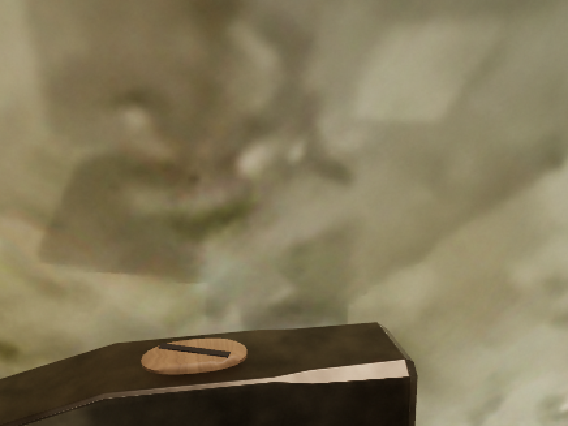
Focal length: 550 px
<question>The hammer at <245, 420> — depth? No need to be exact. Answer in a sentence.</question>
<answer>The camera is 11 cm from the hammer at <245, 420>.</answer>
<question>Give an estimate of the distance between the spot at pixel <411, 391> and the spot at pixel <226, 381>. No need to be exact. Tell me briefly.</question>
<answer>Looks like 4 cm.</answer>
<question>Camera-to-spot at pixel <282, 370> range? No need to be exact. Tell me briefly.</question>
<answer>12 cm, roughly.</answer>
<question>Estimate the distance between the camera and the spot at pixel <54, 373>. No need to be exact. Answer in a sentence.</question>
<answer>Its depth is about 12 cm.</answer>
